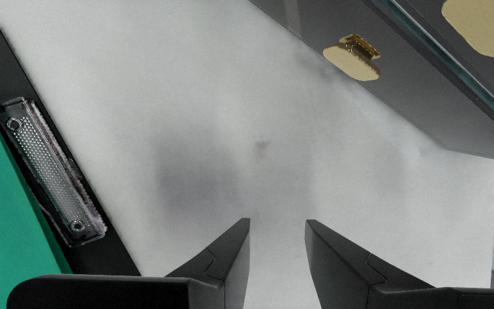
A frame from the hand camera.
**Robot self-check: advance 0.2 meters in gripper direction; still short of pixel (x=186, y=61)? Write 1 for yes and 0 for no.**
0

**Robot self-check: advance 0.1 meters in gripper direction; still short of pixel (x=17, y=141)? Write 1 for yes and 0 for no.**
0

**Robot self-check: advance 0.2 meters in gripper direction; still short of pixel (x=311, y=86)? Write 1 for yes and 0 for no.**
0

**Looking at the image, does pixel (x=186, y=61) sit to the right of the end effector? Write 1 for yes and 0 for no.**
0

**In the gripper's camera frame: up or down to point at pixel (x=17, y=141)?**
Up

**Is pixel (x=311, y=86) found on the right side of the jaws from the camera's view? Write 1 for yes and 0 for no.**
1

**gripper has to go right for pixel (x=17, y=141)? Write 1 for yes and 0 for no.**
0

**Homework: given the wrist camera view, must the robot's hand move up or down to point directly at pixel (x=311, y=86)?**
Up

